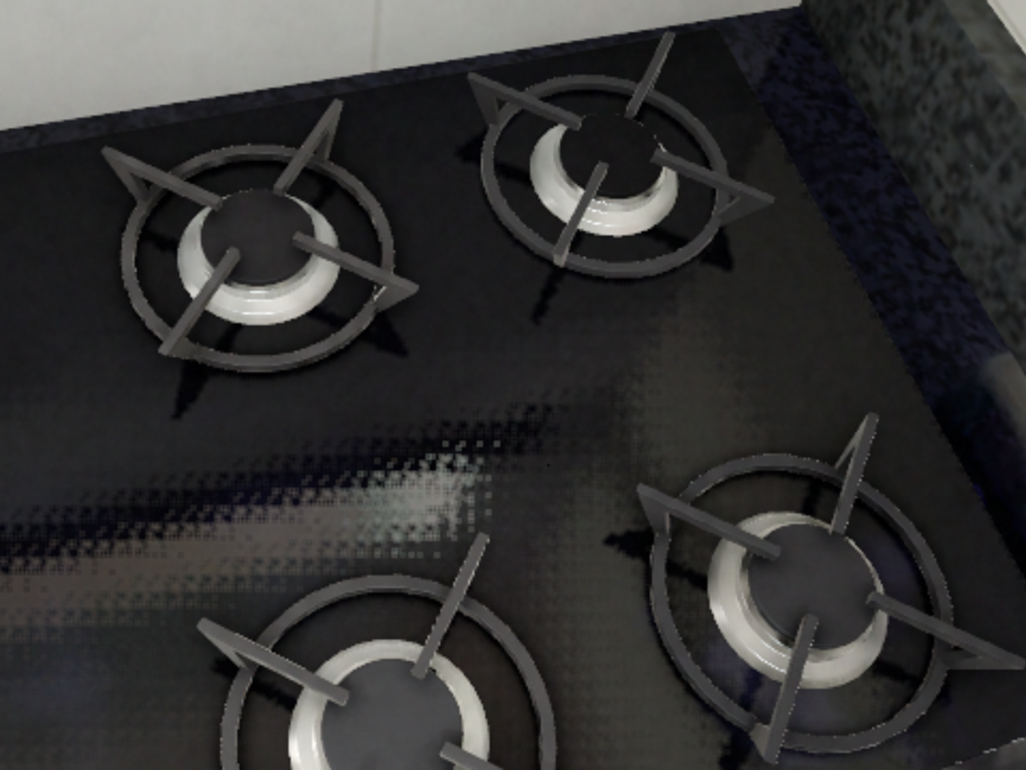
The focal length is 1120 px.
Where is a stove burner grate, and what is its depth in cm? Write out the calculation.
Pixel: (973, 647)
Edges: (743, 457), (889, 737)
Apparent span = sqrt((889 - 743)**2 + (737 - 457)**2) = 316 px
True span ~ 15.6 cm
Depth = focal length * true span / apparent span = 1120 * 15.6 / 316 = 55.3 cm
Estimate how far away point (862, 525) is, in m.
0.604
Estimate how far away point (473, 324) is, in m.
0.645
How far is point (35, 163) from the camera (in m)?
0.675
